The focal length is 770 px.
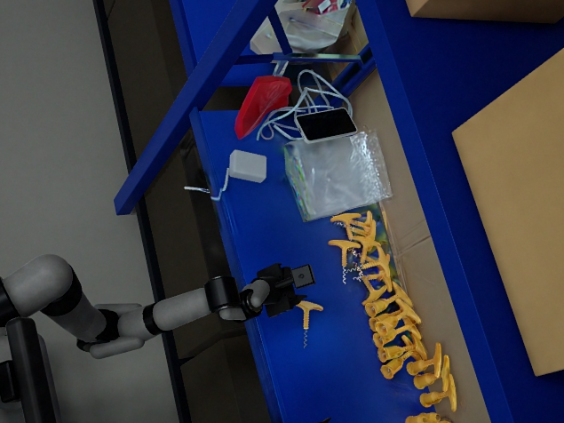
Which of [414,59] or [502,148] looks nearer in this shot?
[502,148]

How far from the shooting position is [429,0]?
120.1cm

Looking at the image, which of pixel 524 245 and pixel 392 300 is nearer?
pixel 524 245

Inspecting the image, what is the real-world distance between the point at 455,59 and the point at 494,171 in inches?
9.31

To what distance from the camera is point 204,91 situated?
1.775m

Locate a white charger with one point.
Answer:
(255,165)

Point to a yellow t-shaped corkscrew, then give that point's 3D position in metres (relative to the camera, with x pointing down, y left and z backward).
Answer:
(309, 307), at (0.217, -0.063, -1.747)

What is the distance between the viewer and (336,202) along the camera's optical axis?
1.895 meters

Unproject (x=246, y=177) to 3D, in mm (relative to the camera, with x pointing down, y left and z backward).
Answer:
(-80, 83, -1800)

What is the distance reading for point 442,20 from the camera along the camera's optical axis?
1.269 m

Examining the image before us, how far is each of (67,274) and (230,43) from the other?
1.948 ft

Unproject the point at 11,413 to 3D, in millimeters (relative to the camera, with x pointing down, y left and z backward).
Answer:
(326, 435, -1237)

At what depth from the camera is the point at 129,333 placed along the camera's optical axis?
1550 mm

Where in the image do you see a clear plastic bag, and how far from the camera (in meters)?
(337, 166), 1.925 meters

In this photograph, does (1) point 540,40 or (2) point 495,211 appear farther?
(1) point 540,40

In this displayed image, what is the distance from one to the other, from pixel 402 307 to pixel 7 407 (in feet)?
3.147

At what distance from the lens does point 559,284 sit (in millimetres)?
1018

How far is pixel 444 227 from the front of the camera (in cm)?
111.5

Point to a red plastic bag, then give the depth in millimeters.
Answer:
(261, 91), 1819 millimeters

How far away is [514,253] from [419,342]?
0.781m

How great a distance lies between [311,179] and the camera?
74.04 inches
